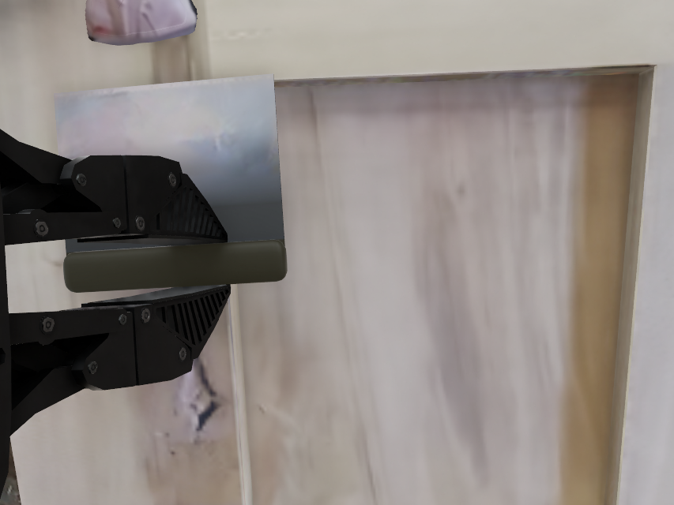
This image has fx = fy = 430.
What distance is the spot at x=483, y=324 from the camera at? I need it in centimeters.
Its depth is about 23.6 cm.
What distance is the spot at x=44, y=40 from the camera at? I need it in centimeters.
Its depth is about 22.7 cm.
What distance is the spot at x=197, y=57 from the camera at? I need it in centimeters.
Its depth is about 21.9 cm.
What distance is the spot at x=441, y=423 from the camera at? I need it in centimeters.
Its depth is about 24.8 cm.
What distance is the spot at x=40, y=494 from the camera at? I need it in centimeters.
Its depth is about 27.2 cm.
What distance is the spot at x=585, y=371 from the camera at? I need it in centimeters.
Its depth is about 23.3 cm.
